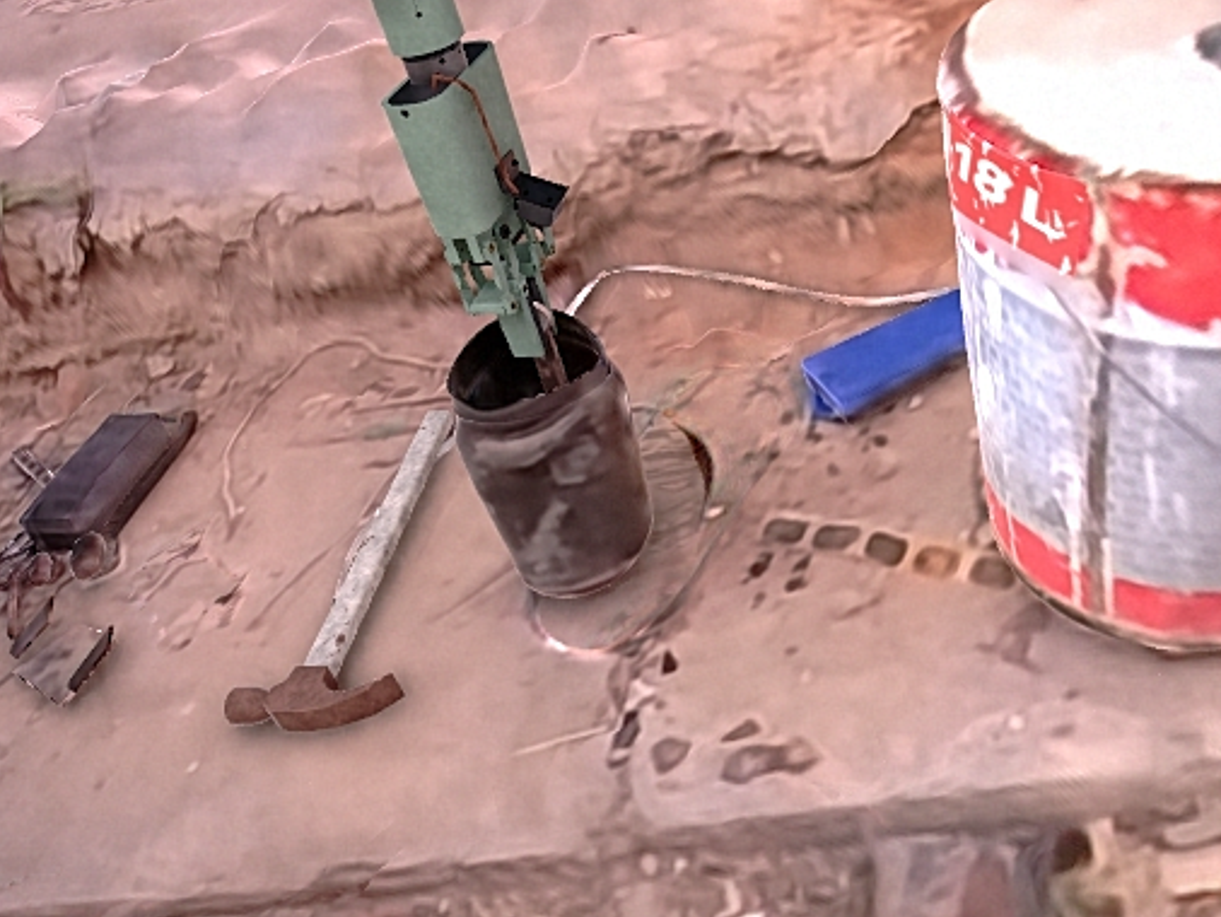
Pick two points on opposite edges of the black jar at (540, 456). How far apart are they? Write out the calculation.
Physical size ~ 11.9 cm
Edge pixels: (468, 472), (636, 436)
Size in pixels = sqrt((636 - 468)**2 + (472 - 436)**2) = 172 px
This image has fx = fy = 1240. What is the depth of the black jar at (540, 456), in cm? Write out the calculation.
Depth = focal length * physical size / size in pixels = 1240 * 11.9 / 172 = 85.8 cm
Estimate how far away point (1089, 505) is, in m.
0.71
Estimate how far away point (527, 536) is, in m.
0.87
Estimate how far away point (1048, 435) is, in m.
0.71
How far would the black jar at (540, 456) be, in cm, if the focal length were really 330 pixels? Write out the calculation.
Depth = focal length * physical size / size in pixels = 330 * 11.9 / 172 = 22.8 cm
